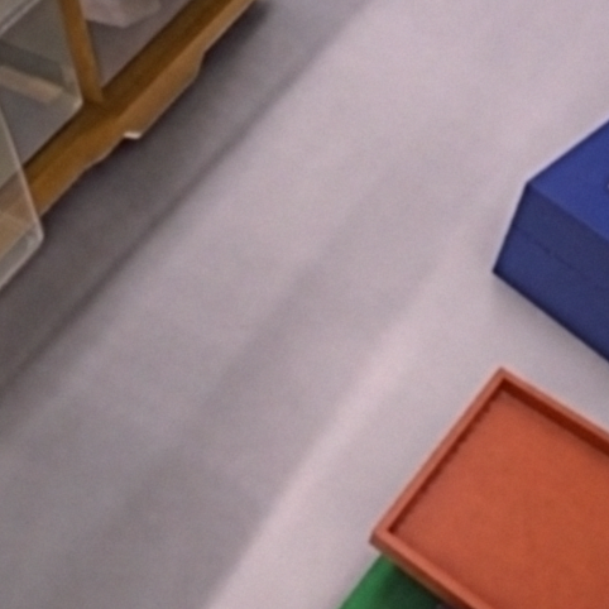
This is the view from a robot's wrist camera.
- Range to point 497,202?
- 0.353 m
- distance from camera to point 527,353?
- 0.307 m
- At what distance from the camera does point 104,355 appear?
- 0.300 m
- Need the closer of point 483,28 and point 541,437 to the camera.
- point 541,437
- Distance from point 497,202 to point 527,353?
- 0.078 m
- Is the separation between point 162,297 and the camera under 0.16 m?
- no
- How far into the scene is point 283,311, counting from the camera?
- 0.315 m
